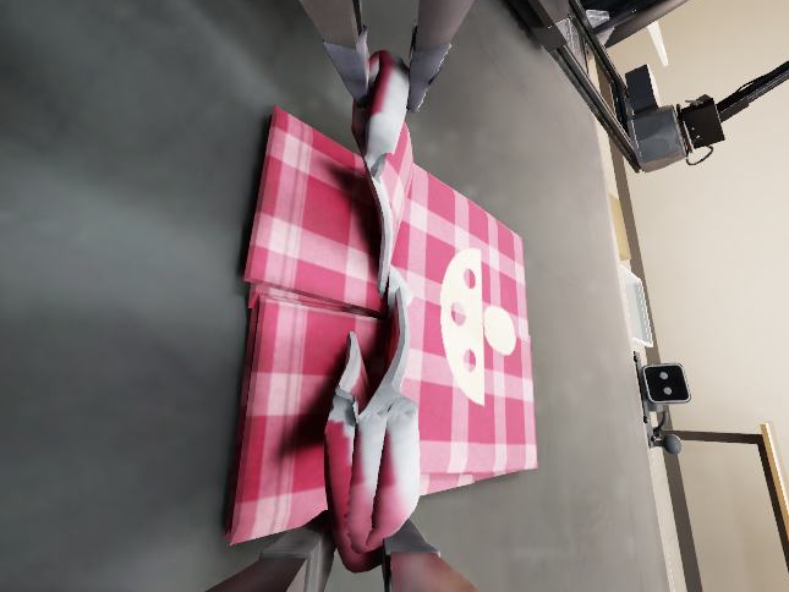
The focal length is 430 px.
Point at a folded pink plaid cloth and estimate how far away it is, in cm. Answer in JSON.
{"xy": [385, 384], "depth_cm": 13.4}
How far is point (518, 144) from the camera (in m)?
0.42
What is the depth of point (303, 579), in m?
0.10
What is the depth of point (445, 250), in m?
0.25
